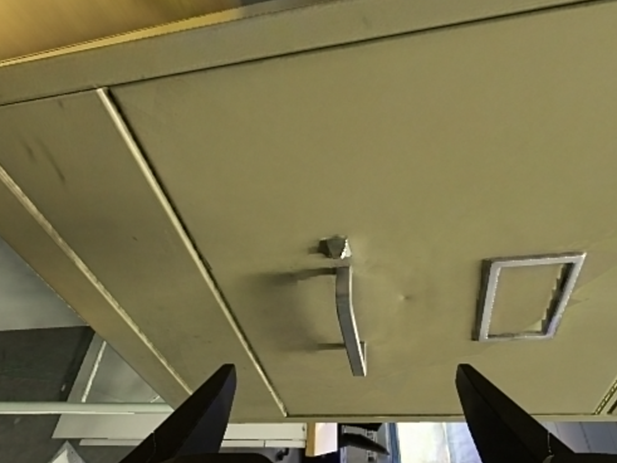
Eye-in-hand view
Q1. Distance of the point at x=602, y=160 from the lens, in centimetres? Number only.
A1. 14.2

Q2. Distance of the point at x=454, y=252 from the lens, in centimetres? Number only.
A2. 19.1

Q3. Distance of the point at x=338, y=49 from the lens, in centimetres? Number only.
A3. 12.9

